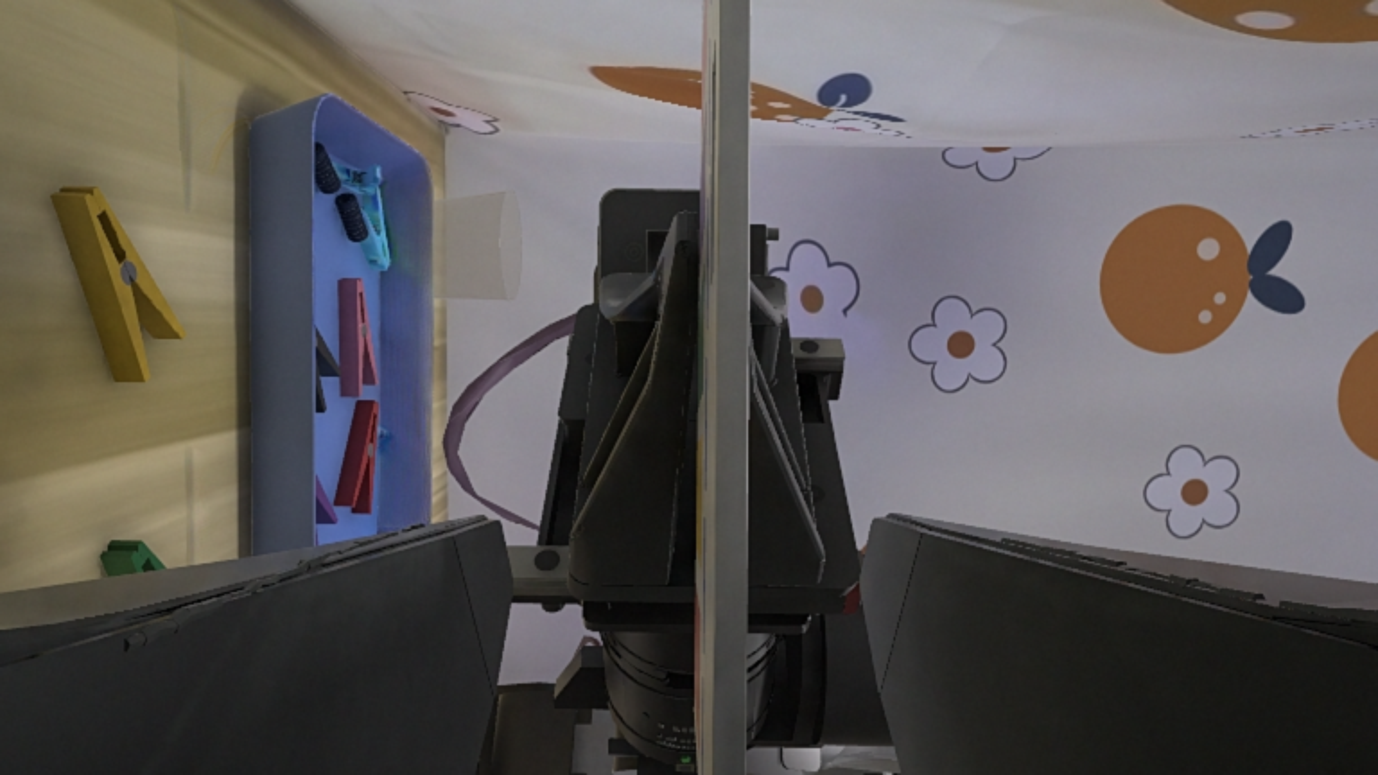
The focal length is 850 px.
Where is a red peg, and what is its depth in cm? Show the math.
Pixel: (354, 485)
Endpoints: (352, 512), (360, 400)
Apparent span = √((360 - 352)² + (512 - 400)²) = 112 px
Actual span ≈ 7.1 cm
Distance from the camera = focal length × actual span / apparent span = 850 × 7.1 / 112 = 53.9 cm
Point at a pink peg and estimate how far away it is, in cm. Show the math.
Pixel: (350, 293)
Endpoints: (356, 278), (359, 396)
Apparent span = √((359 - 356)² + (396 - 278)²) = 118 px
Actual span ≈ 7.1 cm
Distance from the camera = focal length × actual span / apparent span = 850 × 7.1 / 118 = 51.1 cm
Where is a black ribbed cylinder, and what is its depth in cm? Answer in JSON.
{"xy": [343, 205], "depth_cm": 49.8}
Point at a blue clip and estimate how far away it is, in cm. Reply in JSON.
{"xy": [374, 241], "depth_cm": 53.8}
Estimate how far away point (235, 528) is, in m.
0.406
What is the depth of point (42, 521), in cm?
28.4
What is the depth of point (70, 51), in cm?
29.3
